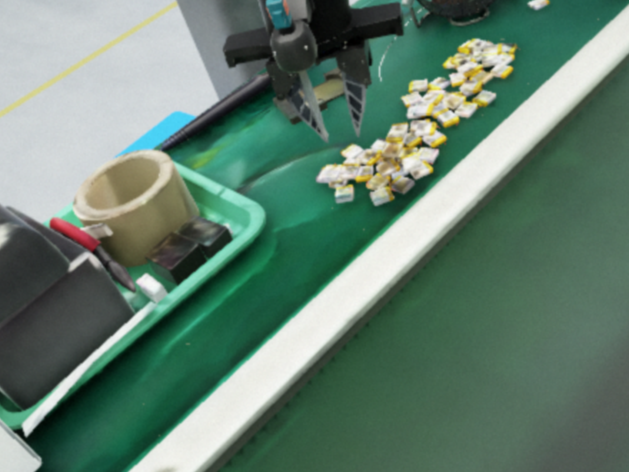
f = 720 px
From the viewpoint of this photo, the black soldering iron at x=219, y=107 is 81.6 centimetres away.
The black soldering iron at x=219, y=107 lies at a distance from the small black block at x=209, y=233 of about 22.2 centimetres.
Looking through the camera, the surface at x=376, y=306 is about 56.2 centimetres away.
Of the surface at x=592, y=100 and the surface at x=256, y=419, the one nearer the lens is the surface at x=256, y=419.
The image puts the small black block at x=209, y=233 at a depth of 64.3 centimetres.
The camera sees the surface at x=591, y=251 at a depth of 55.0 centimetres.
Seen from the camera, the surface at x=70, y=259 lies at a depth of 56.5 centimetres.
